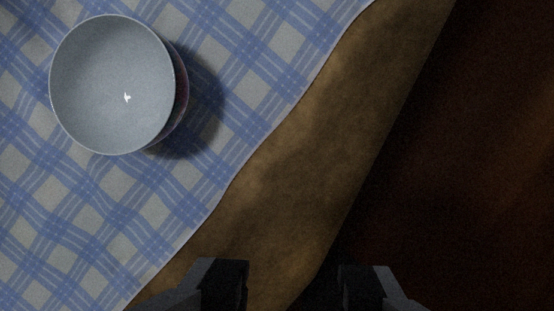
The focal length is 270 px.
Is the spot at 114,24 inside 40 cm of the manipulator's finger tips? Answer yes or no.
yes
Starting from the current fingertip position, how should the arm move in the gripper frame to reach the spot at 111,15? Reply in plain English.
Travel 15.0 cm to the left, 13.2 cm up and 13.7 cm forward.
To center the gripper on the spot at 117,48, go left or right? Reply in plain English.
Left, as far as I can tell.
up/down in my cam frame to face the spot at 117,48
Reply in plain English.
It has to go up to point at the spot at 117,48.
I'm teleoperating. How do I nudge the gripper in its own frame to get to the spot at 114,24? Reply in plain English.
In the gripper's own frame, the offset from the fingertips to the spot at 114,24 is 15.7 cm to the left, 13.0 cm up and 15.1 cm forward.
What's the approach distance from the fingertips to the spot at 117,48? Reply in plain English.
About 17.1 cm.
